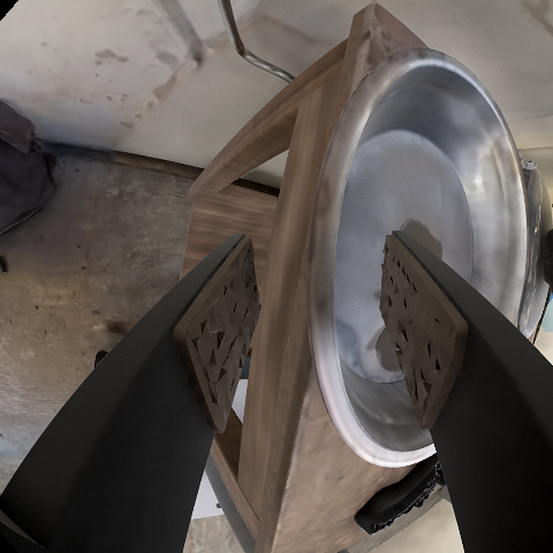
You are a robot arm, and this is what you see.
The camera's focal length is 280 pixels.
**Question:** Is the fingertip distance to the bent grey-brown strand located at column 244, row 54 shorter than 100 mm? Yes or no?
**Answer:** No.

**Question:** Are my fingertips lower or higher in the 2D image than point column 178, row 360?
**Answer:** Higher.

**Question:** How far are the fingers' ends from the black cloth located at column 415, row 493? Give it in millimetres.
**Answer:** 212 mm.

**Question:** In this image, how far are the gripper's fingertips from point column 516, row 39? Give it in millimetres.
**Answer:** 266 mm.

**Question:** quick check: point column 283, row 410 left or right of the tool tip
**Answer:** Left.

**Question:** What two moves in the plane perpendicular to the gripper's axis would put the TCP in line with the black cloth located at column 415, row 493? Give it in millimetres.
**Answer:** Right by 81 mm, down by 196 mm.

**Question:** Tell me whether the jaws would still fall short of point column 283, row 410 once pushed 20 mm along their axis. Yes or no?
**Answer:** No.

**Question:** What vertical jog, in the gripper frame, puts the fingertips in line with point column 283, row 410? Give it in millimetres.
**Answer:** Down by 73 mm.

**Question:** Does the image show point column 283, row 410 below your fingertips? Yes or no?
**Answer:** Yes.

